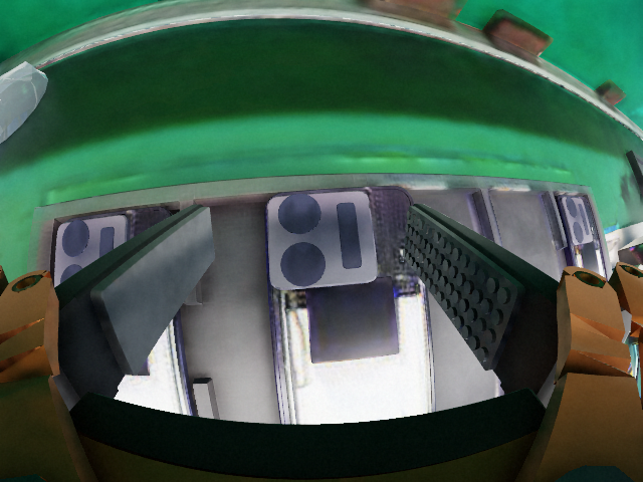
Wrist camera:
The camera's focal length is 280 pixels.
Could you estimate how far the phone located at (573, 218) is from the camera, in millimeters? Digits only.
188

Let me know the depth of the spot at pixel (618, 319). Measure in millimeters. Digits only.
21

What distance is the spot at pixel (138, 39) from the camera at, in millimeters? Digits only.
187

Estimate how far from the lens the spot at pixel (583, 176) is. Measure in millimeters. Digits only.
266

